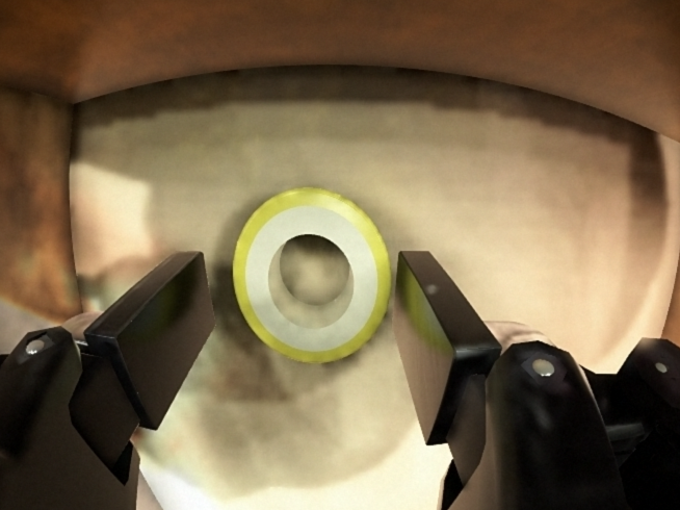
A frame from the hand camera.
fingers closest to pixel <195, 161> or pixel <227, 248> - pixel <227, 248>
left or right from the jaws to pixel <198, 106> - left
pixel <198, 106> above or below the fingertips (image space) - above
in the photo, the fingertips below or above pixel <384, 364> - above
